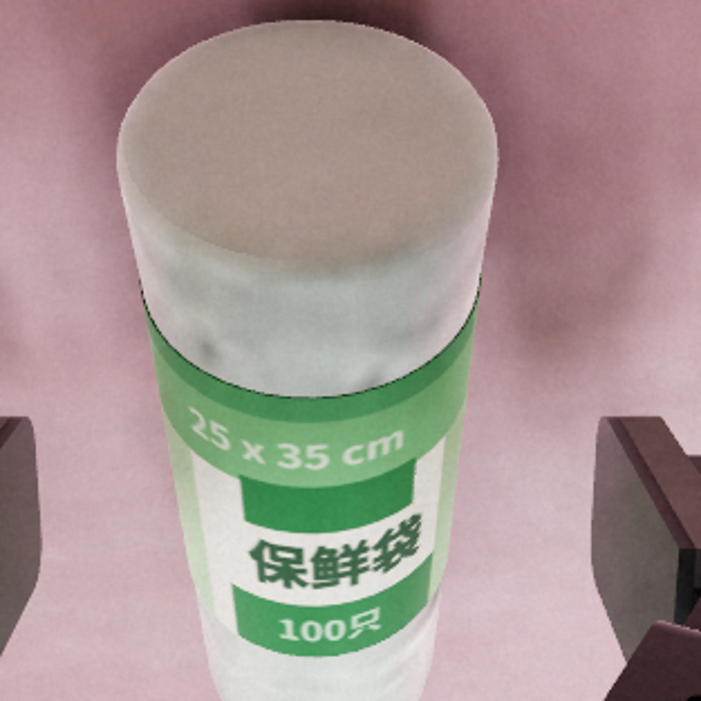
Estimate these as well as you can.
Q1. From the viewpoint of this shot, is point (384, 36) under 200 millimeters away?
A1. Yes

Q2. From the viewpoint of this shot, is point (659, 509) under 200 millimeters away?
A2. Yes

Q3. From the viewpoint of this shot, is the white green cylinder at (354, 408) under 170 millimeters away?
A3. Yes

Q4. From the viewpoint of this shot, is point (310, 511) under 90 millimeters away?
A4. No

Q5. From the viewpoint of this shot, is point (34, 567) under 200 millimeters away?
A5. Yes

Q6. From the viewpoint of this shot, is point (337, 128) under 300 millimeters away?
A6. Yes

